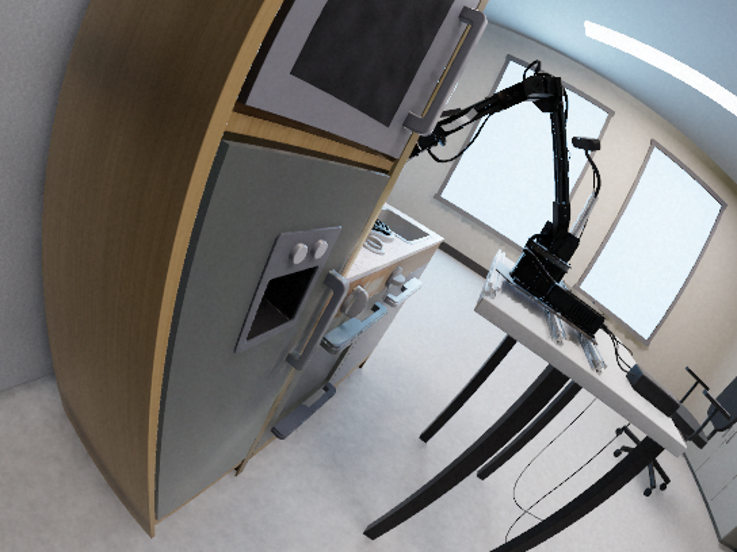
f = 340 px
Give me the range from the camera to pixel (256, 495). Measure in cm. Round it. 66
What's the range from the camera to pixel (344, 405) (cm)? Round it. 109
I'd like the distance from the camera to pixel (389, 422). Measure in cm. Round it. 111
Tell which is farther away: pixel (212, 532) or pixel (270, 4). pixel (212, 532)
